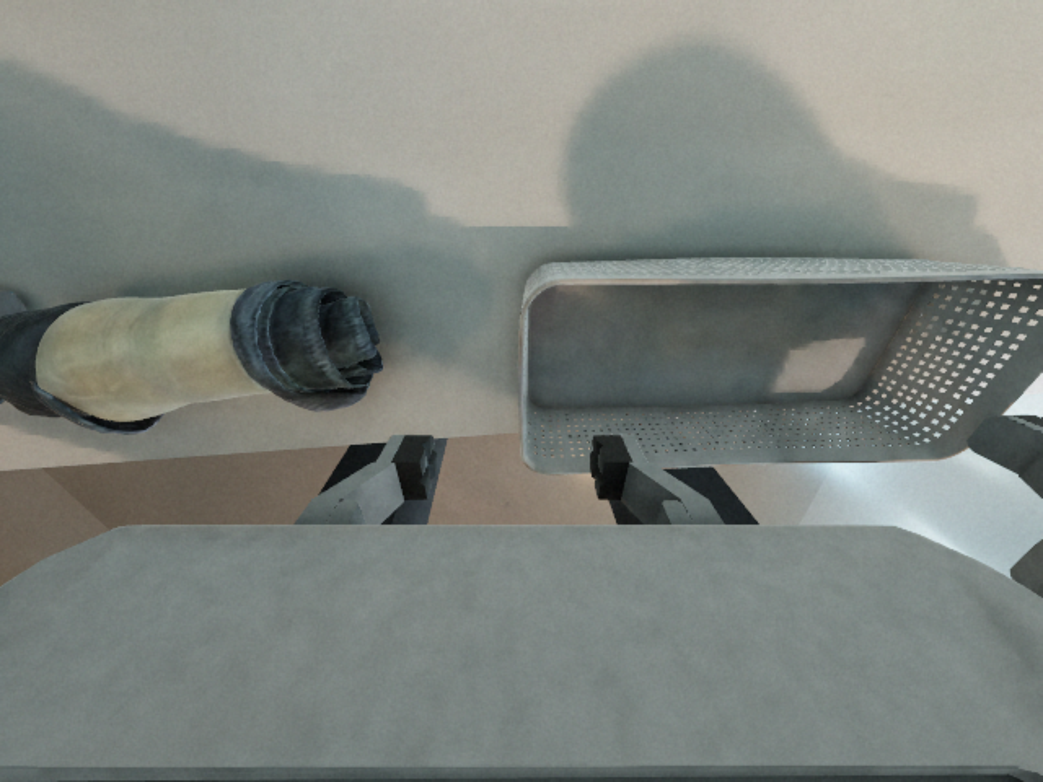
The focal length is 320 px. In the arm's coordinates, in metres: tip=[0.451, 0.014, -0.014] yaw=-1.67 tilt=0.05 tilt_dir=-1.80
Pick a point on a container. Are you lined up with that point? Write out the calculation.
Container: pixel (678, 351)
Where the gripper would land: (509, 359)
Gap right in the picture ~ 0.104 m
Gap up in the picture ~ 0.004 m
Picture right, in the arm's axes = (cos(yaw), sin(yaw)) = (cos(-1.67), sin(-1.67)) = (-0.099, -0.995)
Picture up, in the arm's axes = (-sin(yaw), cos(yaw)) = (0.995, -0.099)
Move = gap right * picture right + gap up * picture up = 0.104 * (-0.099, -0.995) + 0.004 * (0.995, -0.099) = (-0.006, -0.104) m
Target = tip + move = (0.451, 0.014) + (-0.006, -0.104) = (0.445, -0.090) m
Distance to move = sqrt((-0.006)**2 + (-0.104)**2) = 0.104 m
Lined up (within 0.02 m)? 0.104 >= 0.02, so no
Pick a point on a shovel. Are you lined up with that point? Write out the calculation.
Shovel: pixel (87, 352)
Where the gripper would land: (509, 359)
Gap right in the picture ~ -0.171 m
Gap up in the picture ~ 0.030 m
Picture right, in the arm's axes = (cos(yaw), sin(yaw)) = (cos(-1.67), sin(-1.67)) = (-0.099, -0.995)
Picture up, in the arm's axes = (-sin(yaw), cos(yaw)) = (0.995, -0.099)
Move = gap right * picture right + gap up * picture up = -0.171 * (-0.099, -0.995) + 0.030 * (0.995, -0.099) = (0.047, 0.167) m
Target = tip + move = (0.451, 0.014) + (0.047, 0.167) = (0.498, 0.181) m
Distance to move = sqrt(0.047**2 + 0.167**2) = 0.173 m
Lined up (within 0.02 m)? 0.173 >= 0.02, so no
